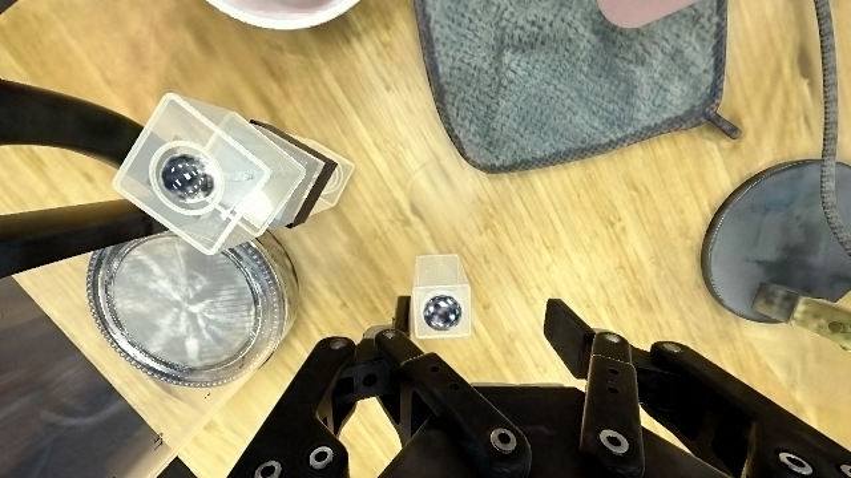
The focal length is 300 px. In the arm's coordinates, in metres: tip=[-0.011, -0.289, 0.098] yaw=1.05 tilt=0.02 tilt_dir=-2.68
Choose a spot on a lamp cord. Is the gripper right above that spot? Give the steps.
Lamp cord: at (830, 110)
Spot straight below the gripper: (467, 286)
Offset right in the image: about 0.268 m
Offset up in the image: about 0.123 m
Image right, in the arm's axes = (cos(yaw), sin(yaw)) = (cos(1.05), sin(1.05)) = (0.498, 0.867)
Image up, in the arm's axes = (-sin(yaw), cos(yaw)) = (-0.867, 0.498)
Move = offset right * image right + offset up * image up = 0.268 * (0.498, 0.867) + 0.123 * (-0.867, 0.498) = (0.027, 0.294) m
Goal = tip + move = (-0.011, -0.289) + (0.027, 0.294) = (0.016, 0.005) m
Distance to move = sqrt(0.027^2 + 0.294^2) = 0.295 m
Lined up (within 0.02 m)? 0.295 >= 0.02, so no
